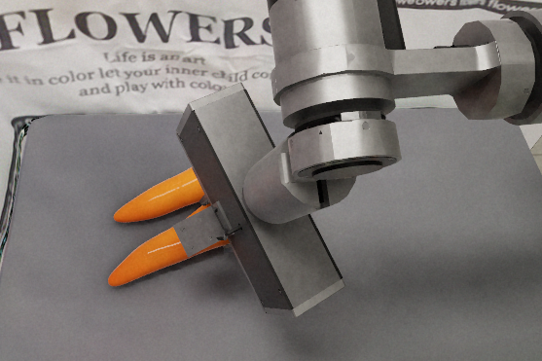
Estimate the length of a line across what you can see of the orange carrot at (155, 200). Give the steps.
True size ≈ 3.0 cm
Opposite edges: (149, 187), (163, 214)
Size in the image = √((163 − 149)² + (214 − 187)²) = 30 px
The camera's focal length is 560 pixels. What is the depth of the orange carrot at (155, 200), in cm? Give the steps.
Distance = focal length × true size / size in the image = 560 × 3.0 / 30 = 56.0 cm
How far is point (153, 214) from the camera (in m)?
0.555
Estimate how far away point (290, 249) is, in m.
0.378
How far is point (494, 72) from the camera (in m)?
0.267
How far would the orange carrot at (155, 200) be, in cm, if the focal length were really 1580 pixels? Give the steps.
Distance = focal length × true size / size in the image = 1580 × 3.0 / 30 = 158.0 cm
